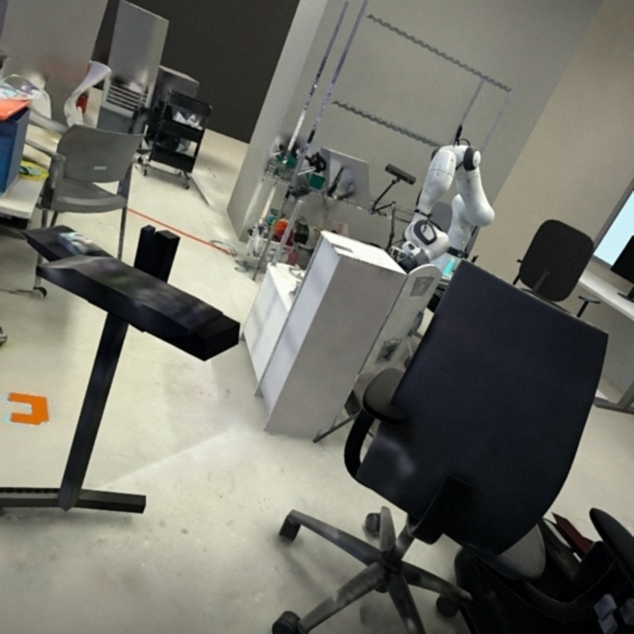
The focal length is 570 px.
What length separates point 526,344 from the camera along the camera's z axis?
4.050ft

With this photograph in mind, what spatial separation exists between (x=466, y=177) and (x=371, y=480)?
1.626 metres

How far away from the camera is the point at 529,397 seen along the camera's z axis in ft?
4.166

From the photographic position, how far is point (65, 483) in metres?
1.565

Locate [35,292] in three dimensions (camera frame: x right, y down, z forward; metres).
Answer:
(-1.271, -0.110, 2.560)

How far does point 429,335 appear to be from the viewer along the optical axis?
130.5 cm

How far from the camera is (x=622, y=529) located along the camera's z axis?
4.467 ft

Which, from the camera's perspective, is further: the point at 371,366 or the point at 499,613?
the point at 371,366

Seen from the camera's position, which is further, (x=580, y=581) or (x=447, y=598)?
(x=447, y=598)

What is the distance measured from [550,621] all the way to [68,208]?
239.2cm

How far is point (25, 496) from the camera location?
1.552 m

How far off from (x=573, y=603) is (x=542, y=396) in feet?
1.675

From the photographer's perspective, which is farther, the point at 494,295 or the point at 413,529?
the point at 413,529

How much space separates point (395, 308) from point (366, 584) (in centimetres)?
102.6

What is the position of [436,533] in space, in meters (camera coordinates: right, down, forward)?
(0.291, 0.529, 1.382)

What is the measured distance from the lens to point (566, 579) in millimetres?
1579

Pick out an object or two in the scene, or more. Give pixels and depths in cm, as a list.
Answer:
- chair (514, 409): 128.4 cm
- white curved panel (403, 320): 234.9 cm

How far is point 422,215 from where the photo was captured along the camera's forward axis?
2.473 metres
